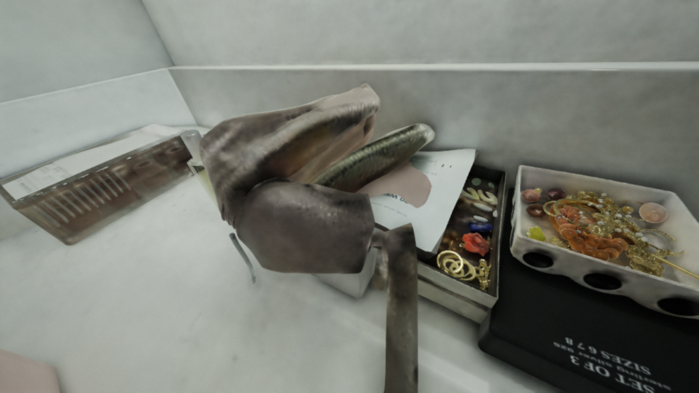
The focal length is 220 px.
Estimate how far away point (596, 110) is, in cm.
18.7
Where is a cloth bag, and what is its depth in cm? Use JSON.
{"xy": [276, 211], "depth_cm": 13.2}
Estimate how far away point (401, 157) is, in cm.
22.8
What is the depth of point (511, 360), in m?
0.154
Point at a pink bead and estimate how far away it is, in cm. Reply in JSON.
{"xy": [657, 215], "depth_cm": 17.9}
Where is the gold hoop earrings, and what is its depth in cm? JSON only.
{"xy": [461, 276], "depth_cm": 16.7}
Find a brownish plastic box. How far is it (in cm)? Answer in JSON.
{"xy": [93, 198], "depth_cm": 29.5}
